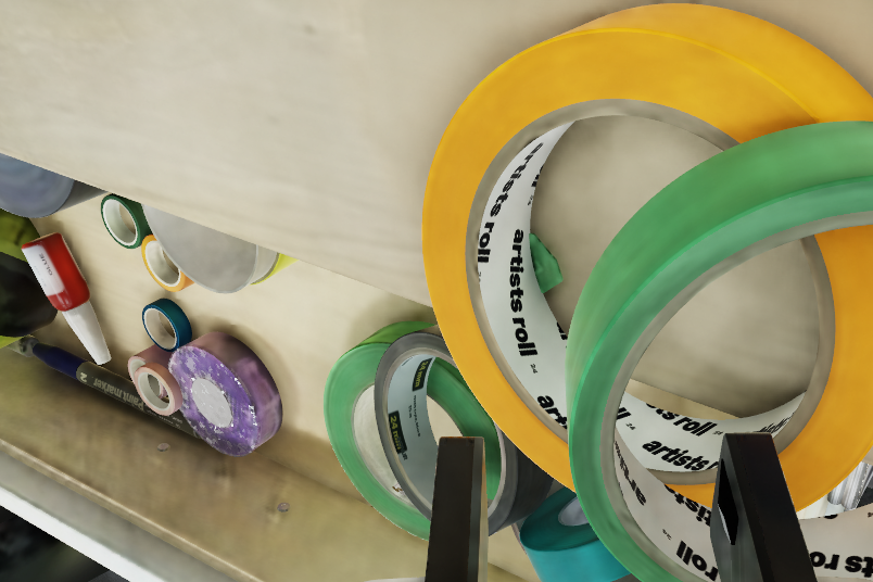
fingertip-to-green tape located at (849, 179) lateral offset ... Right: 3.4 cm.
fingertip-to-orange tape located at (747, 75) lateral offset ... Right: 2.6 cm.
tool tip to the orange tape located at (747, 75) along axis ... 4.6 cm.
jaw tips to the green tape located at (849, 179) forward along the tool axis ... 1.1 cm.
